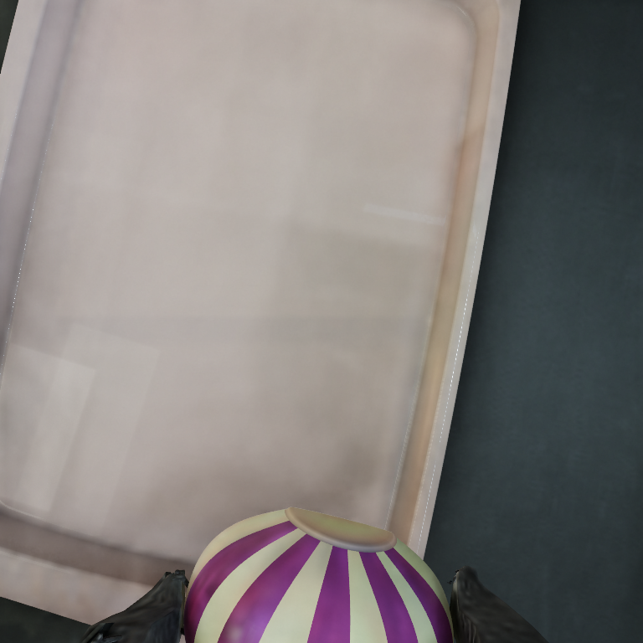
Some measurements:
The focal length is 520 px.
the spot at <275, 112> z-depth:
0.166 metres
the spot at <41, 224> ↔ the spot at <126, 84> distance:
0.052 metres
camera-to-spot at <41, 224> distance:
0.164 metres
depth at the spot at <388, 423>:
0.162 metres
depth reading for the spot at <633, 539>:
0.164 metres
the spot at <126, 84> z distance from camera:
0.167 metres
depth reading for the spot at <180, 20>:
0.168 metres
